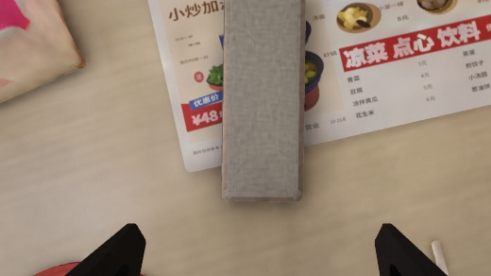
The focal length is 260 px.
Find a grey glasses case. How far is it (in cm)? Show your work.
Pixel: (279, 95)
Edge pixels: (222, 94), (304, 95)
Size in pixels = sqrt((304 - 222)^2 + (95 - 94)^2) = 82 px
True size: about 5.8 cm
Depth = focal length * true size / size in pixels = 260 * 5.8 / 82 = 18.4 cm
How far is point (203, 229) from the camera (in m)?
0.211
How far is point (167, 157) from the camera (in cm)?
21.2
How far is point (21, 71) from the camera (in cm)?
19.0
